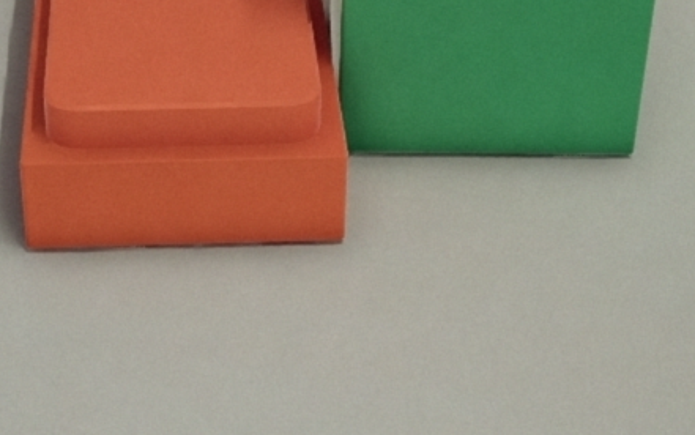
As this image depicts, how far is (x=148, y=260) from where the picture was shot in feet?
0.596

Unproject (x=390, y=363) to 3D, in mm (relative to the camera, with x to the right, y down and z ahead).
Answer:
(4, 13, 170)

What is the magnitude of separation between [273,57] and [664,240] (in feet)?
0.140

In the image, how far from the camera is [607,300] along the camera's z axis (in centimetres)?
17.9

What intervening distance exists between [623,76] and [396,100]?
0.076 ft

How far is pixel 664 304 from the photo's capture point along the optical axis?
0.178m

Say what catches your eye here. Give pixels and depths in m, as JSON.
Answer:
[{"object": "small orange block", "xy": [147, 123], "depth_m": 0.177}]

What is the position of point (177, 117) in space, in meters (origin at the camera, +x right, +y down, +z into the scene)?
(-0.016, -0.009, 0.177)

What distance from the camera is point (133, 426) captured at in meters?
0.162

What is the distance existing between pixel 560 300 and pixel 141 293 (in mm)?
40

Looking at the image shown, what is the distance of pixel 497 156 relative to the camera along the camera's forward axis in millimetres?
198

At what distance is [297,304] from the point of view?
0.579ft

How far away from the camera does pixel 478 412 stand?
0.165m

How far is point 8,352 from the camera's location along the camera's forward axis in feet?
0.556
